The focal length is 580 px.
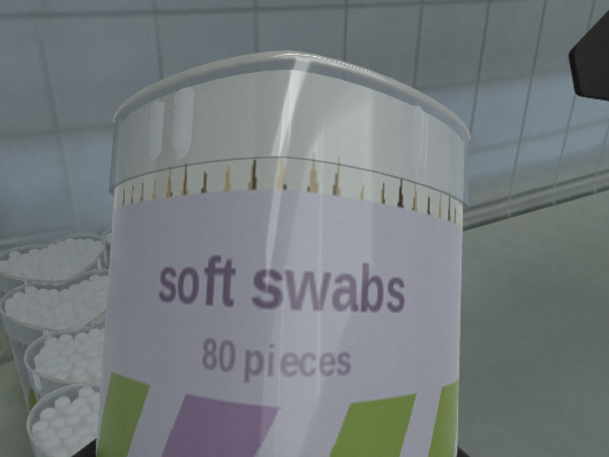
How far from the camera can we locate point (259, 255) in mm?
68

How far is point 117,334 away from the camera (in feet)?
0.28

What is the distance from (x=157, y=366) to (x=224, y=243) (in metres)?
0.02

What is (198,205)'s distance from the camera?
74mm

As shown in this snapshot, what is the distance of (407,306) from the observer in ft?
0.26

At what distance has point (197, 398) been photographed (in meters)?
0.07

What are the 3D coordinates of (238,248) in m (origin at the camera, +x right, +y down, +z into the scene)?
(-0.008, 0.002, 0.069)

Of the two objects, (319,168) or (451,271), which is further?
(451,271)

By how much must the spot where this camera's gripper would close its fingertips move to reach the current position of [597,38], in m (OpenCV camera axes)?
(0.096, -0.101, 0.076)

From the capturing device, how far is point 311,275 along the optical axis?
0.07 metres

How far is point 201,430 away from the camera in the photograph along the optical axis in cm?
6.9

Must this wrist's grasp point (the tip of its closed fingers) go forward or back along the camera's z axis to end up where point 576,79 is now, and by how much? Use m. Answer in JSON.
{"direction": "forward", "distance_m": 0.076}

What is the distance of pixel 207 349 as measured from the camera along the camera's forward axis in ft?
0.23

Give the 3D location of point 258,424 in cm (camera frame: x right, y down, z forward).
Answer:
(-0.5, 2.2, 6.6)

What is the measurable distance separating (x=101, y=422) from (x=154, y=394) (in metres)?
0.02

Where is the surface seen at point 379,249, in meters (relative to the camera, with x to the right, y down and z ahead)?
(0.010, 0.003, 0.074)

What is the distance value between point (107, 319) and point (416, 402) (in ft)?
0.16

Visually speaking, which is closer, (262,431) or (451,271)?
(262,431)

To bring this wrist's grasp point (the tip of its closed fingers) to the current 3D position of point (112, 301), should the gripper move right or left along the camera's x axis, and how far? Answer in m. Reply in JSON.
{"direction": "left", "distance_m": 0.025}

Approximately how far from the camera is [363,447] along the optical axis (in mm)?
71

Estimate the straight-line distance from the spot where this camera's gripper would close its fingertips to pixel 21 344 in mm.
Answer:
232
